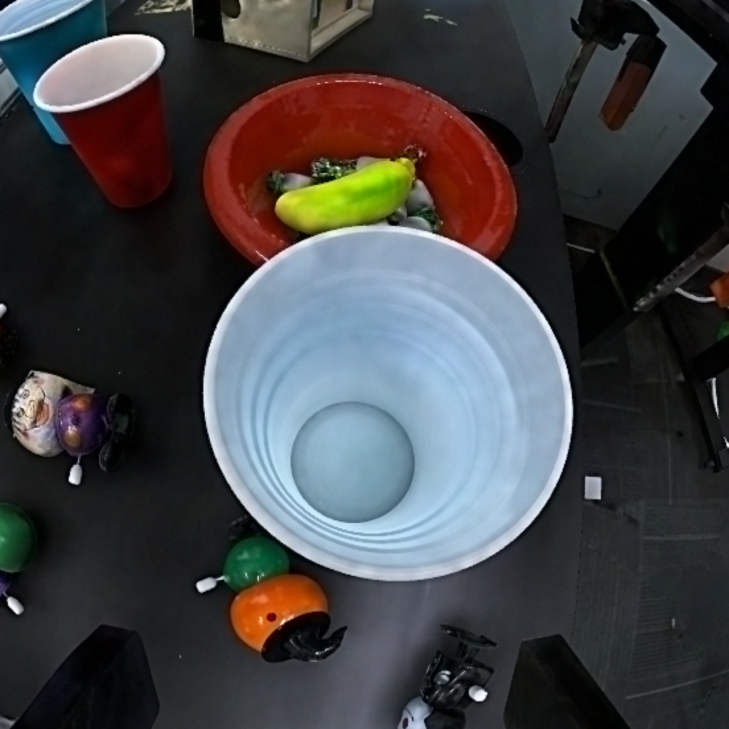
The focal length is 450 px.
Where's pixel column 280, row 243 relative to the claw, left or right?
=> left
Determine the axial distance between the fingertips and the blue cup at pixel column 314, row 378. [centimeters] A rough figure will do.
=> 13
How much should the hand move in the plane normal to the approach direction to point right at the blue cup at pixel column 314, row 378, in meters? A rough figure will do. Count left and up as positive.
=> 0.01, 0.04
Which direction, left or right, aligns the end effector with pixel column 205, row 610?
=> left
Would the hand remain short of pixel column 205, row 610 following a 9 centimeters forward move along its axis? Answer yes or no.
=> Yes
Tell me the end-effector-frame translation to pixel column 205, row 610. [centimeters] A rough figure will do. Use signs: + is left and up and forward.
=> 6, -7, 11
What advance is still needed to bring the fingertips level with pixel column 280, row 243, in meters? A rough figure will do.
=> 0.14
